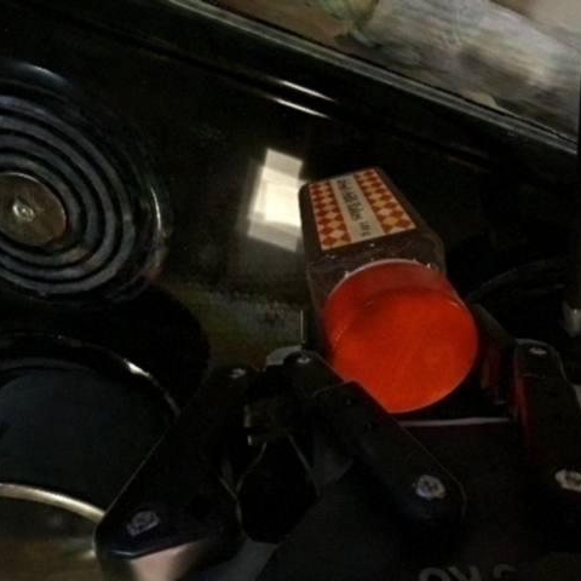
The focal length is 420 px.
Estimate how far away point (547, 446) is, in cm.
8.1
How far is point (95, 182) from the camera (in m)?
0.284
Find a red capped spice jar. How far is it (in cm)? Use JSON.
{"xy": [373, 233], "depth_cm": 17.6}
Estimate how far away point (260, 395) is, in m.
0.116
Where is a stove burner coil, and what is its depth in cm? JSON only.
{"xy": [10, 377], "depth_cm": 37.3}
